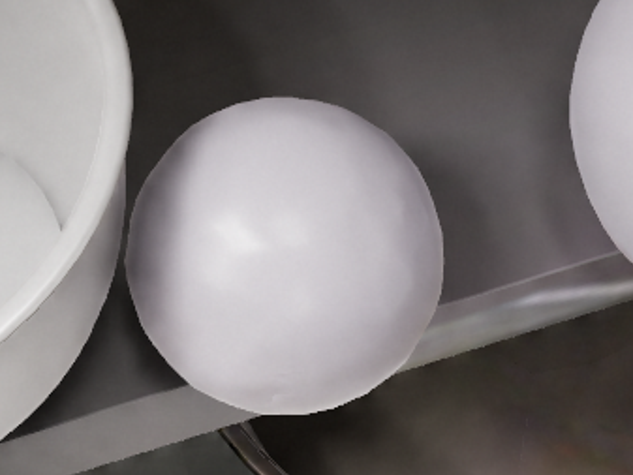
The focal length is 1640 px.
1. Is it more than 22cm from the camera to the point at 121,350? (yes/no)
Yes.
2. Relative to the camera, is the point at 160,464 nearer than the point at 491,297? (yes/no)
No.
3. Which one's further back, the point at 391,231 or the point at 200,98?
The point at 200,98.
